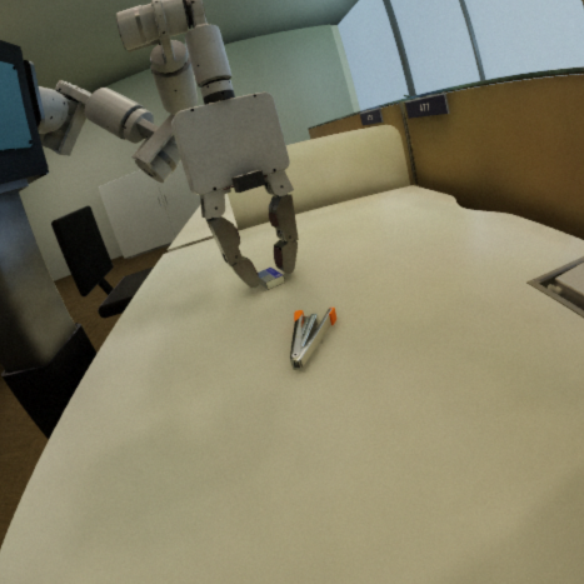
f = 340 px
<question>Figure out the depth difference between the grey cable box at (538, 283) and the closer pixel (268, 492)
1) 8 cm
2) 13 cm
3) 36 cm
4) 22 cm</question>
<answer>2)</answer>
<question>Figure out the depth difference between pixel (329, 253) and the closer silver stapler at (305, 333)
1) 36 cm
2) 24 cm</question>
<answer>2)</answer>
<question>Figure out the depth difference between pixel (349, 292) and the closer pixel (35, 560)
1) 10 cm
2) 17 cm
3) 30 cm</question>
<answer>3)</answer>
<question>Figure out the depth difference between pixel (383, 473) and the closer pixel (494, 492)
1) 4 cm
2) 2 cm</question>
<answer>1)</answer>
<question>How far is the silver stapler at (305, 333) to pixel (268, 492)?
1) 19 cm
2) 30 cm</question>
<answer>1)</answer>
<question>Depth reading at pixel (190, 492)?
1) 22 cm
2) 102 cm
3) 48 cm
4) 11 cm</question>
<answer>1)</answer>
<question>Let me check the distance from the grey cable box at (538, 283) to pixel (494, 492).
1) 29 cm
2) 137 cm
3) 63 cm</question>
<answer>1)</answer>
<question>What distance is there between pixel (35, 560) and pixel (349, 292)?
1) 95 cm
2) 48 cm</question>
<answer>2)</answer>
